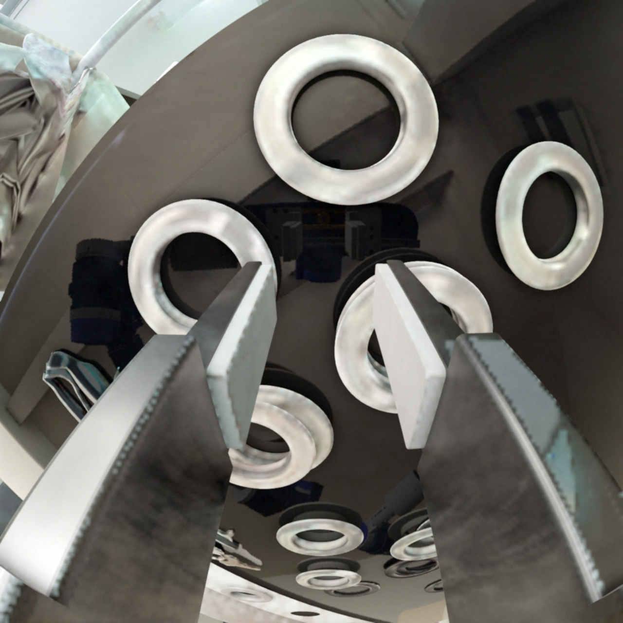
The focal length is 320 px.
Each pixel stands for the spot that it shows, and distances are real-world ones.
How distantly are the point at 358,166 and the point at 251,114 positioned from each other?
46 mm

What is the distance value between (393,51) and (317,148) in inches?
1.89

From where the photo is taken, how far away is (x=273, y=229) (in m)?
0.120

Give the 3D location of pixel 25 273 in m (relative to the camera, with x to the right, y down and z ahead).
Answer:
(-0.166, -0.022, 0.129)

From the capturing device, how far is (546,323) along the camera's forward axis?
5.14 inches

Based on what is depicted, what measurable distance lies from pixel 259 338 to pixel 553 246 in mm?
138

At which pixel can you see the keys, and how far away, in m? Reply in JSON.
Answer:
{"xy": [85, 377], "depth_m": 0.151}

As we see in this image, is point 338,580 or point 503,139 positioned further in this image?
point 338,580

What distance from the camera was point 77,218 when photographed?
0.118m

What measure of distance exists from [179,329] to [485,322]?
0.126 metres

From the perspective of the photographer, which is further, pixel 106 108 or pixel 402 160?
pixel 106 108

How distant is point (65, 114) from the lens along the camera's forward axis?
268mm

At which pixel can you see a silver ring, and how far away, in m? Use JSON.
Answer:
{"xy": [159, 232], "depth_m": 0.111}

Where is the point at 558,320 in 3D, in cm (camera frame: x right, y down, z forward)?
(12.9, 0.4, 12.9)

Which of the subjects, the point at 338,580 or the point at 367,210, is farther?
the point at 338,580

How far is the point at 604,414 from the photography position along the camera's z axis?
0.157 m

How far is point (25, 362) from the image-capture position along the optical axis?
15.5 cm

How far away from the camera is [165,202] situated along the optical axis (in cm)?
11.6

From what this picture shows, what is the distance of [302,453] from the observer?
140mm
